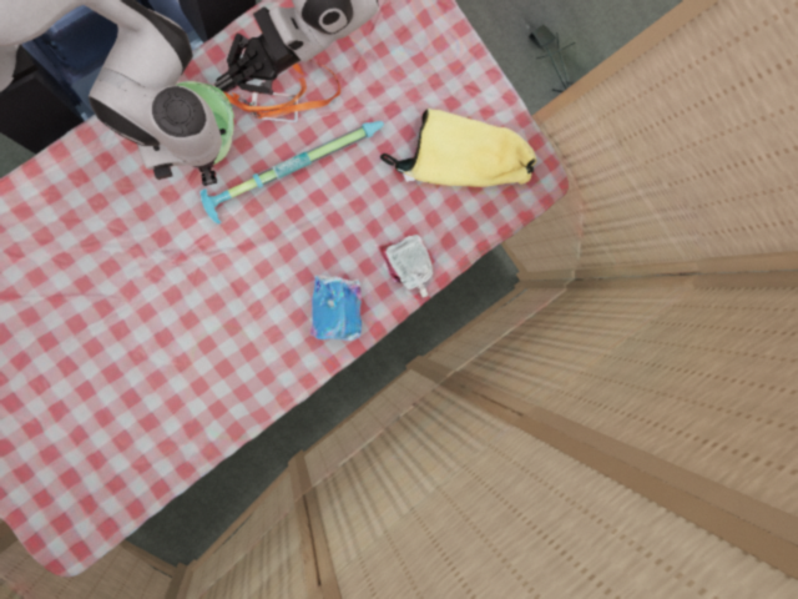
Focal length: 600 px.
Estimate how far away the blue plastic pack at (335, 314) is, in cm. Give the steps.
Physical span ≈ 12.8 cm
Endpoints: (334, 339), (339, 277)
Span in pixels = √((339 − 334)² + (339 − 277)²) = 62 px
Distance from the camera = focal length × physical span ÷ span in pixels = 600 × 12.8 ÷ 62 = 123.9 cm
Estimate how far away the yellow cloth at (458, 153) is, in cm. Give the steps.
Physical span ≈ 14.9 cm
Endpoints: (454, 185), (463, 117)
Span in pixels = √((463 − 454)² + (185 − 117)²) = 69 px
Distance from the camera = focal length × physical span ÷ span in pixels = 600 × 14.9 ÷ 69 = 129.6 cm
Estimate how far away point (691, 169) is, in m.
1.109
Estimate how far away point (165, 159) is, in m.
0.972
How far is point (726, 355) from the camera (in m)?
0.951
